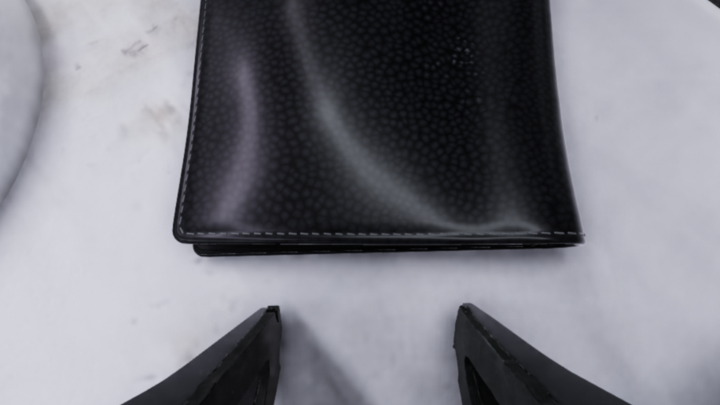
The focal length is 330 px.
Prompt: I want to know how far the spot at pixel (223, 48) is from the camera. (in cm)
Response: about 10.4 centimetres

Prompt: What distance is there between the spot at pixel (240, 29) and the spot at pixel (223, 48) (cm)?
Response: about 0.8 centimetres

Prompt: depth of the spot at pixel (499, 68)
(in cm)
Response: about 9.8 centimetres

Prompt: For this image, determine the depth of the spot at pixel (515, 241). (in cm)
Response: about 8.5 centimetres

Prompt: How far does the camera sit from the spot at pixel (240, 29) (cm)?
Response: about 10.4 centimetres

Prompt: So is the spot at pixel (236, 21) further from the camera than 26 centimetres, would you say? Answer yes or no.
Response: no

